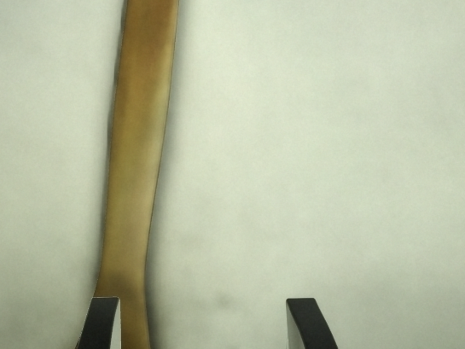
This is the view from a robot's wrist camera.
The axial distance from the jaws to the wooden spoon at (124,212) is 0.10 m.
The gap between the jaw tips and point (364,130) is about 0.13 m.
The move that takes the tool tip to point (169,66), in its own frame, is 0.01 m to the left, 0.06 m up and 0.13 m forward.
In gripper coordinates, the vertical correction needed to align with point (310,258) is 0.02 m down.
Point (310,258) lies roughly 0.11 m from the fingertips.
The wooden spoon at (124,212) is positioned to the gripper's left.
